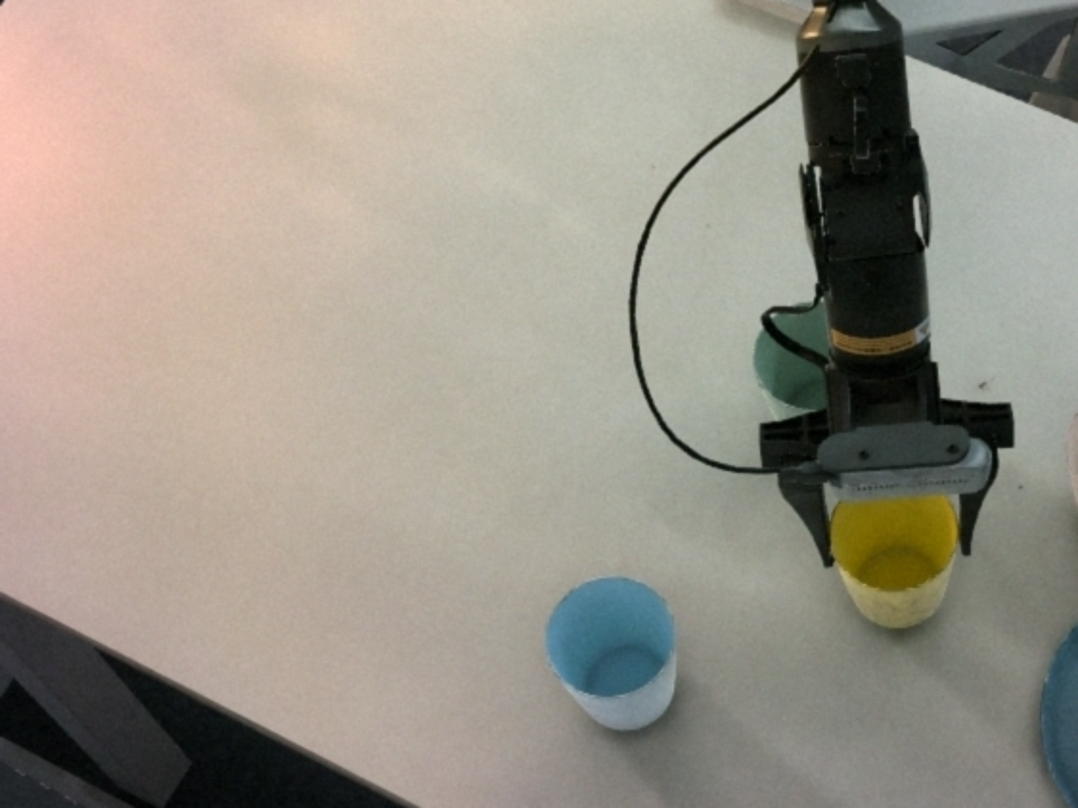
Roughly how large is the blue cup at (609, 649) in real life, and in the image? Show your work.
Physical size ≈ 9.3 cm
Opposite edges: (609, 576), (609, 727)
Apparent size = 727 - 576 = 151 px
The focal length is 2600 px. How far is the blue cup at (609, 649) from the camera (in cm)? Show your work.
Depth = focal length * physical size / apparent size = 2600 * 9.3 / 151 = 160.1 cm
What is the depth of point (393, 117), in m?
1.75
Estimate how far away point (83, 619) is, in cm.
160.8
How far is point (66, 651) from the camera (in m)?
2.06
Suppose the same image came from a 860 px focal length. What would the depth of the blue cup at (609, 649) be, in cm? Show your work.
Depth = focal length * physical size / apparent size = 860 * 9.3 / 151 = 53.0 cm
